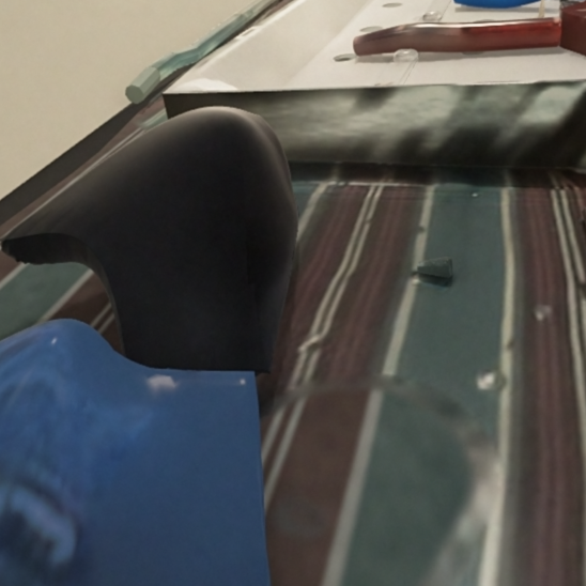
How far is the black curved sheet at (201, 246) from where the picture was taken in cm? The camera is 18.2 centimeters from the black curved sheet at (201, 246).
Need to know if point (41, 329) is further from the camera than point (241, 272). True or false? False.
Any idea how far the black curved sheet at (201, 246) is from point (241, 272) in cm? 1.3 centimeters
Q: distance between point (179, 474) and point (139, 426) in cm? approx 1.4 centimeters
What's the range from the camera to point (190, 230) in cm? 18.4 centimeters from the camera.
